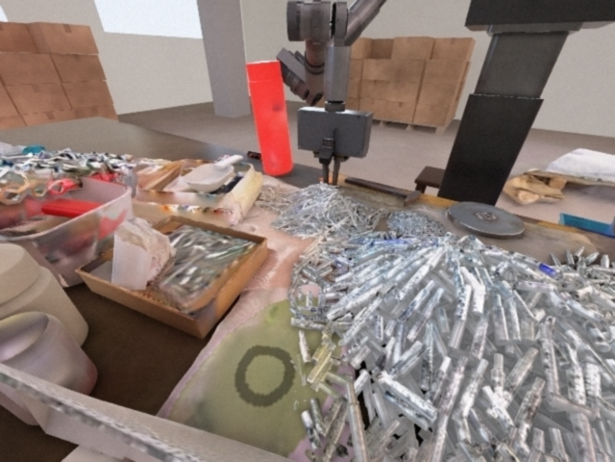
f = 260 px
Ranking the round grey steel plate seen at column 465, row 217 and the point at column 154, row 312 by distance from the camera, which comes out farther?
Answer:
The round grey steel plate seen at column 465, row 217 is the farther one.
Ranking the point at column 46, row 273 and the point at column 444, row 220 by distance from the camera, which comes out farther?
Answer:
The point at column 444, row 220 is the farther one.
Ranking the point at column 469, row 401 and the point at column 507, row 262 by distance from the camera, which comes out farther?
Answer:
The point at column 507, row 262 is the farther one.
